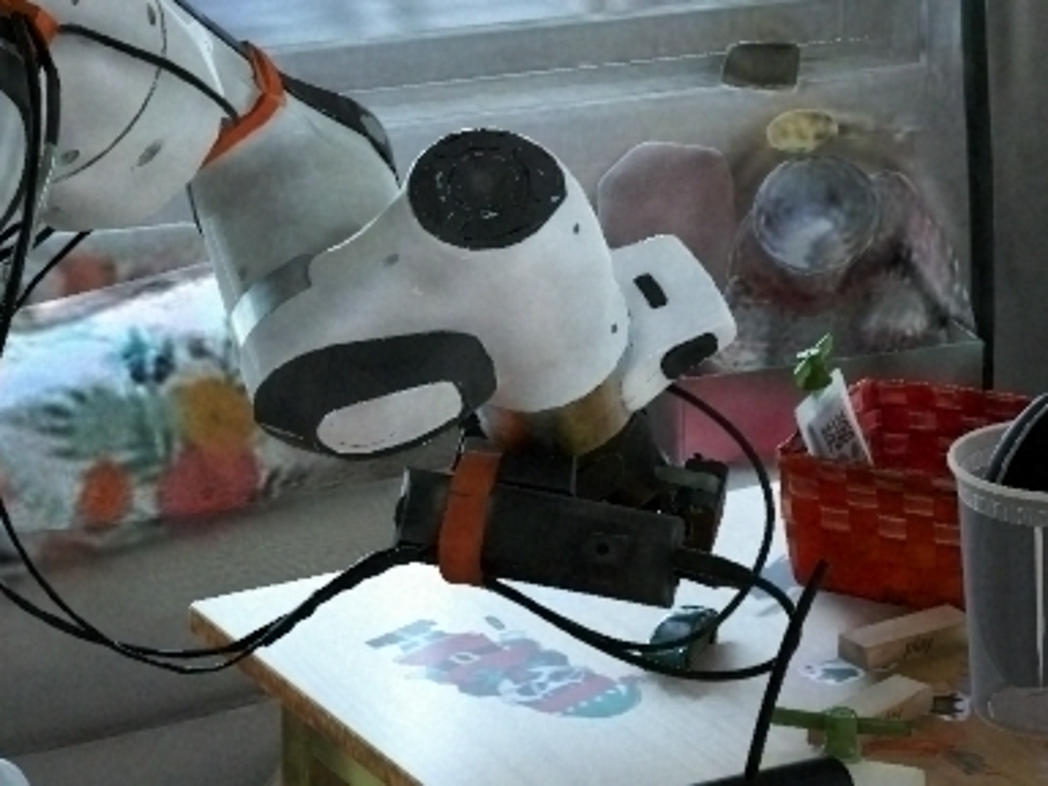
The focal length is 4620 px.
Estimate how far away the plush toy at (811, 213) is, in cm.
404.2
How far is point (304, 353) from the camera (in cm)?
210.0
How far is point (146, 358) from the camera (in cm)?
362.2
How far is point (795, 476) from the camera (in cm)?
252.3
